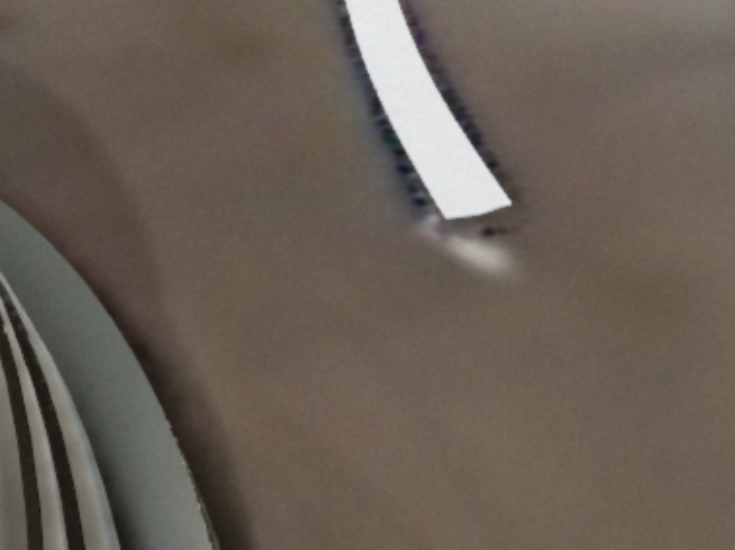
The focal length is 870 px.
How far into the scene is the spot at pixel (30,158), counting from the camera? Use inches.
5.3
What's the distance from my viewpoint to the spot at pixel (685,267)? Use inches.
4.2
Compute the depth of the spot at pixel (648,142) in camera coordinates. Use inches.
4.8
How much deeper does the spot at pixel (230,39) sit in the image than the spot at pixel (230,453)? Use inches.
2.4
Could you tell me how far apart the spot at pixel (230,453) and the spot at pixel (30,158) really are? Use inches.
2.6
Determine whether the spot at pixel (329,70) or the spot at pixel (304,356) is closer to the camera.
spot at pixel (304,356)
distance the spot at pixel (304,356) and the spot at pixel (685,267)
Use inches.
1.9
